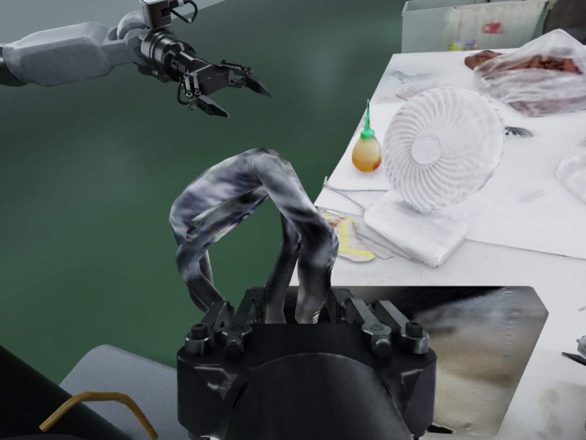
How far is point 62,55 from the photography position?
57.8 cm

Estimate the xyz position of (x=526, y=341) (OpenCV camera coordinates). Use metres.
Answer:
(0.186, 0.096, 0.255)

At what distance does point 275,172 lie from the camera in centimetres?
15.4

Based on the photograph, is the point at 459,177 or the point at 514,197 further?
the point at 514,197

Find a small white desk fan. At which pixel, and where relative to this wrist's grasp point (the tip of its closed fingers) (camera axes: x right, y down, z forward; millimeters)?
(447, 151), offset (193, -136, 174)

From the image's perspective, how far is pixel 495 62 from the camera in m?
0.888

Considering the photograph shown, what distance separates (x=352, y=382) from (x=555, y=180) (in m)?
0.657

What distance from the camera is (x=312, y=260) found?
18.7 centimetres

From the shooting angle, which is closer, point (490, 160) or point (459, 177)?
point (490, 160)

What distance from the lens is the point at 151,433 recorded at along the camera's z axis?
64 mm

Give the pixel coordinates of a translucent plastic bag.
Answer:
(550,72)

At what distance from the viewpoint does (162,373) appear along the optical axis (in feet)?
2.882

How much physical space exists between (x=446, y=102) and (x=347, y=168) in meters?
0.283

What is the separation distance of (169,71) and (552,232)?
669 mm

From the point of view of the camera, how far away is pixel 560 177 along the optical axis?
0.553m

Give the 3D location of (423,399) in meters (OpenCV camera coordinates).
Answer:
(0.044, 0.060, 0.107)

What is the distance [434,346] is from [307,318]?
114 millimetres

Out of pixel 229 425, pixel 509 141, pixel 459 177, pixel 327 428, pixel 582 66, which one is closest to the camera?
pixel 327 428

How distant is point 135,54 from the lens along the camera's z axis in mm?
598

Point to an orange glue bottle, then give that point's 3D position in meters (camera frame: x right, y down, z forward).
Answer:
(368, 151), at (0.144, -0.131, 0.613)
